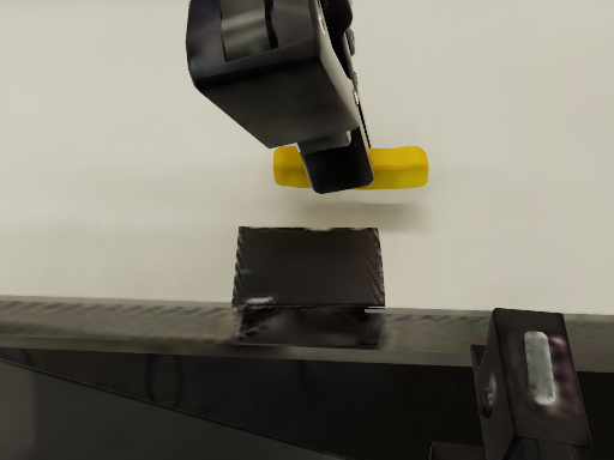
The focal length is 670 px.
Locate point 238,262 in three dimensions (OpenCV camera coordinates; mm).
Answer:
(-24, 11, 231)

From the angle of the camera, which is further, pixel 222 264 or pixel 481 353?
pixel 222 264

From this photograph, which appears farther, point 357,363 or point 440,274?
point 357,363

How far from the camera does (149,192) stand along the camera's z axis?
255mm

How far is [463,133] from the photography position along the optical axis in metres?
0.28

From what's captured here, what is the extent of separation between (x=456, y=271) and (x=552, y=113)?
0.327ft

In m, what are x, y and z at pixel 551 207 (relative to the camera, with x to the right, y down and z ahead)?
(0.088, -0.008, 0.250)

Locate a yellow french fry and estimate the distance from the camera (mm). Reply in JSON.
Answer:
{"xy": [395, 168], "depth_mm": 231}

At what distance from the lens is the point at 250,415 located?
1038mm

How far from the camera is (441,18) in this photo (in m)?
0.34

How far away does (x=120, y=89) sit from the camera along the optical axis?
11.79 inches

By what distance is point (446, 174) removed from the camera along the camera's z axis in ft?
0.86

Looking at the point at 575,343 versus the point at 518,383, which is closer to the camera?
the point at 518,383

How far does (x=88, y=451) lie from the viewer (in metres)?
0.18

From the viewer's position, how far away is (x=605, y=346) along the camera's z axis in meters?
0.23

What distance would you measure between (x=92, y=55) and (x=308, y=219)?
0.15 m

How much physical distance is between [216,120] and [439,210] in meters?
0.10

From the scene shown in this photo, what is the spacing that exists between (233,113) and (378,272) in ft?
0.31
